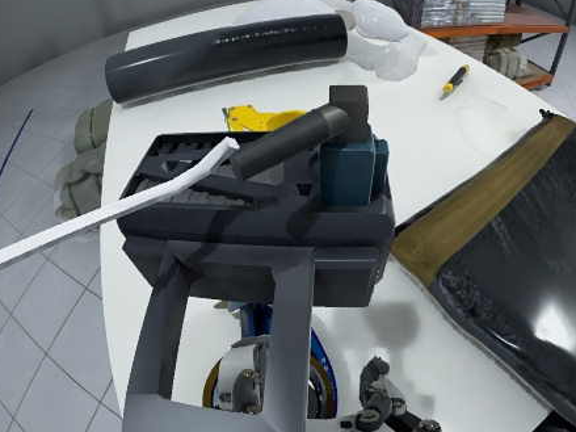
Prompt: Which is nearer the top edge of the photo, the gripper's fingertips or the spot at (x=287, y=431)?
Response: The gripper's fingertips are closer to the top edge than the spot at (x=287, y=431).

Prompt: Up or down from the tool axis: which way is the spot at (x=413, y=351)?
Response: You'd move down.

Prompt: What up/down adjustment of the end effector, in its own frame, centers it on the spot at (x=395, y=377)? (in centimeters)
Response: Go 4.5 centimeters down.

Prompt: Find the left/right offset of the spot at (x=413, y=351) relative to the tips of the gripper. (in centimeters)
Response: 8.4 centimeters to the right.

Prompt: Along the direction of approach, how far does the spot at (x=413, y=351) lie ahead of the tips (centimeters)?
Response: The spot at (x=413, y=351) is 8.1 centimeters ahead.

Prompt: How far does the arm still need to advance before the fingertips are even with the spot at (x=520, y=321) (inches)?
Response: 1.4 inches.

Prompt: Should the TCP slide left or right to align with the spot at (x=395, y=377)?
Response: The spot at (x=395, y=377)? right.

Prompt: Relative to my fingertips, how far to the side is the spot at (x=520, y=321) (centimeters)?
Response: 16.3 centimeters to the right, approximately.

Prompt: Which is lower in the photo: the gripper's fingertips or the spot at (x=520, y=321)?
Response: In the photo, the gripper's fingertips appear lower than the spot at (x=520, y=321).

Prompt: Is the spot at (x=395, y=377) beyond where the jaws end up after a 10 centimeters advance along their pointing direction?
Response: No.

